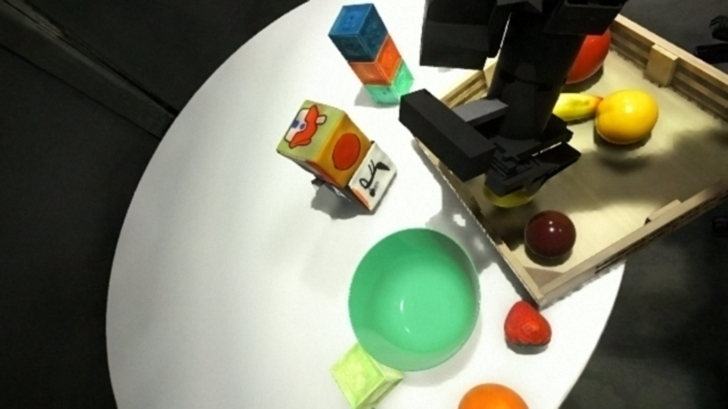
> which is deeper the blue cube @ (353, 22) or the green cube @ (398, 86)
The green cube
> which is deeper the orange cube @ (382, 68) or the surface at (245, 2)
The surface at (245, 2)
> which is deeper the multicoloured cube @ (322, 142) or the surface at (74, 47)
The surface at (74, 47)
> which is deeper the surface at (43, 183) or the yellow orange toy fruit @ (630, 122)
The surface at (43, 183)
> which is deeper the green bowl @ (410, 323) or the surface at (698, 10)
The surface at (698, 10)
